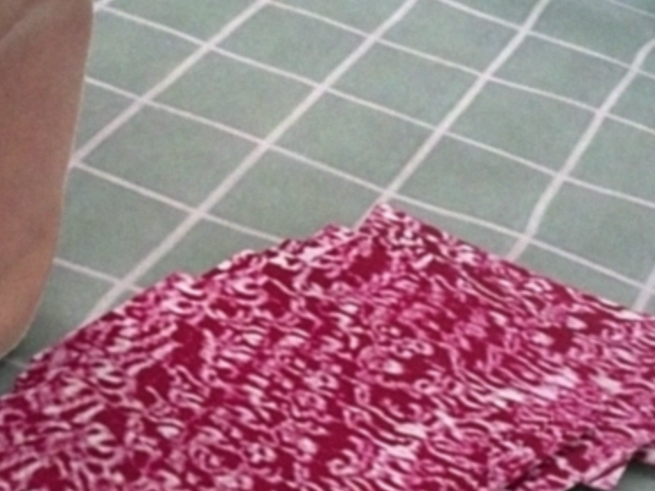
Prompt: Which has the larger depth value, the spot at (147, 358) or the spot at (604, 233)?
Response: The spot at (604, 233).

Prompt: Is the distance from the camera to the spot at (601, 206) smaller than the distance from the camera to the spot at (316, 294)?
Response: No.

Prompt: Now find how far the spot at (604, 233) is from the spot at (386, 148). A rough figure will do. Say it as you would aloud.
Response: Three inches.

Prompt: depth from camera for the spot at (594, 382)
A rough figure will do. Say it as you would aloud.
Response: Twenty-one inches.

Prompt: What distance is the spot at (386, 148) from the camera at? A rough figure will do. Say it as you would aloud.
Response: Twenty-five inches.

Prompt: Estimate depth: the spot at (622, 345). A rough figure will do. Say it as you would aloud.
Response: Twenty-two inches.

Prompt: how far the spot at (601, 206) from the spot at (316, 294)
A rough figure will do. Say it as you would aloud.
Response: Five inches.

